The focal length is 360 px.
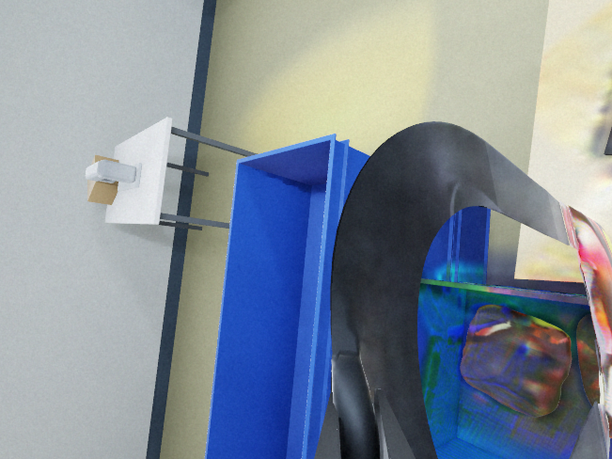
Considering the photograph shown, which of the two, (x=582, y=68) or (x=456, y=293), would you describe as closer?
(x=582, y=68)

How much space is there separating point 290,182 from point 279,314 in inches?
20.54

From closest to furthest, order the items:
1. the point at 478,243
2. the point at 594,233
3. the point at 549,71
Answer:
the point at 594,233 → the point at 549,71 → the point at 478,243

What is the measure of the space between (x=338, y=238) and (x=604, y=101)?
750 mm

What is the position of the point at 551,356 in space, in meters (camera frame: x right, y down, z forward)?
(0.732, 0.377, 1.014)

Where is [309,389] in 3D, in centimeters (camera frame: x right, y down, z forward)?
(1.2, 39.7, 87.3)

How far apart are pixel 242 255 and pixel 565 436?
1167 mm

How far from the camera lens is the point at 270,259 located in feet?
4.502

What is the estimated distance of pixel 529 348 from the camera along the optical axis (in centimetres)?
105.4

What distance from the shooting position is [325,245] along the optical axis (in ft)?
2.947

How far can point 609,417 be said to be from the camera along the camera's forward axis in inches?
13.04

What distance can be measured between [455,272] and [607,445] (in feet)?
3.596

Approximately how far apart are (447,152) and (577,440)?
9.57 inches

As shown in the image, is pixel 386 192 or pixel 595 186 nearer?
pixel 386 192

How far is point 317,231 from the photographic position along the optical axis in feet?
4.738

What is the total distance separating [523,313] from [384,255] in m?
1.208

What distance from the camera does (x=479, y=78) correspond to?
67.39 inches

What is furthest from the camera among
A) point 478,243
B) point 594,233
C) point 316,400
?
point 478,243

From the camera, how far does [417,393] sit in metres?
0.131

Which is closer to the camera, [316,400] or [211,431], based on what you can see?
[316,400]

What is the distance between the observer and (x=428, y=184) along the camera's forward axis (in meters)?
0.175

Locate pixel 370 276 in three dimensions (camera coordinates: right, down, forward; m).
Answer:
(0.024, 0.017, 0.127)

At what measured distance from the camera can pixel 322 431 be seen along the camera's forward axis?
0.079 metres
